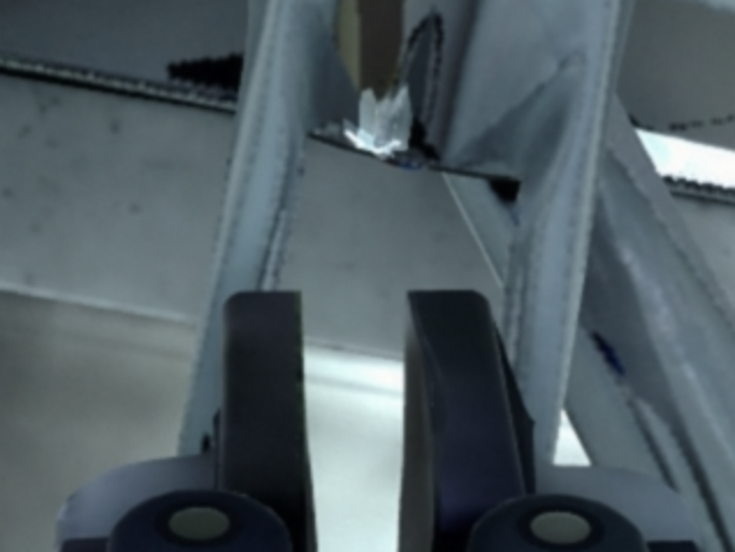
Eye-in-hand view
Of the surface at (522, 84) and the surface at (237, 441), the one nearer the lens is the surface at (237, 441).
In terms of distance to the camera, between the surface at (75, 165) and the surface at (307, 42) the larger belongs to the surface at (75, 165).
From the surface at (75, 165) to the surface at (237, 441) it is 18.2 cm.
